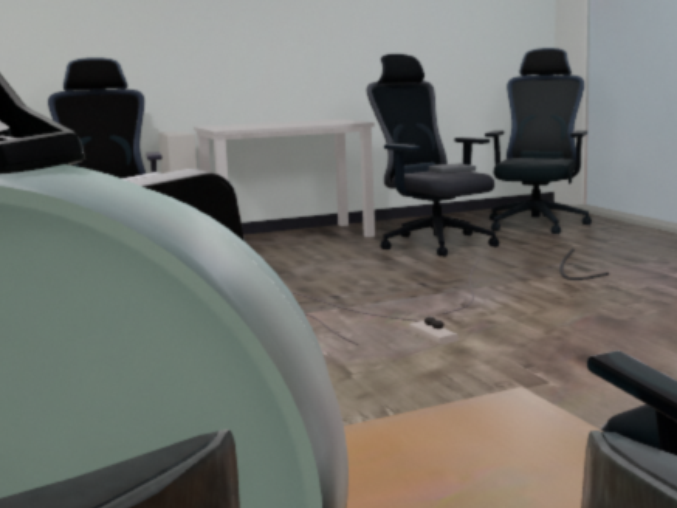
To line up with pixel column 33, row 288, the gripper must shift left.
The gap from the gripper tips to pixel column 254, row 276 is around 1.8 in.
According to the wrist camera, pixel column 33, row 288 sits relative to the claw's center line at 0.2 in up.
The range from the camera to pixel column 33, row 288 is 5.1 in.
